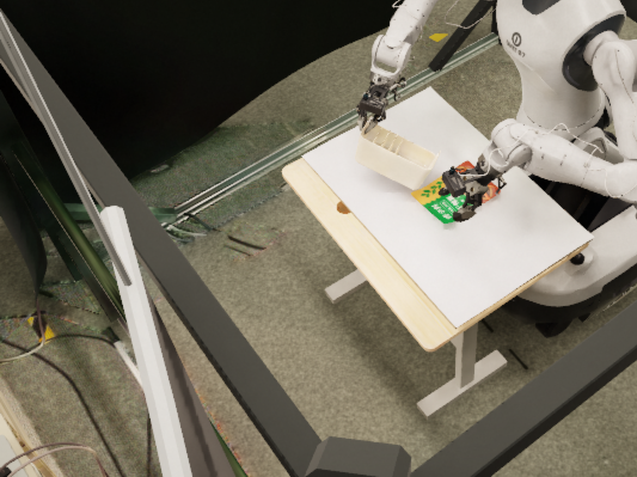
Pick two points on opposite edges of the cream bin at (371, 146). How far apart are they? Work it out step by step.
Actual size ≈ 22.3 cm
Edge pixels: (359, 137), (429, 172)
Size in pixels = sqrt((429 - 359)^2 + (172 - 137)^2) = 78 px
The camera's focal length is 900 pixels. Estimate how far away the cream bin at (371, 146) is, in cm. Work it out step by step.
Depth = focal length * actual size / size in pixels = 900 * 22.3 / 78 = 257.3 cm
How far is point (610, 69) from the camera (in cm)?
214.3
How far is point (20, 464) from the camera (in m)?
2.159
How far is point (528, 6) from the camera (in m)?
2.234
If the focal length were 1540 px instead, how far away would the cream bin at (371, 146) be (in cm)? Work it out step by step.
Depth = focal length * actual size / size in pixels = 1540 * 22.3 / 78 = 440.3 cm
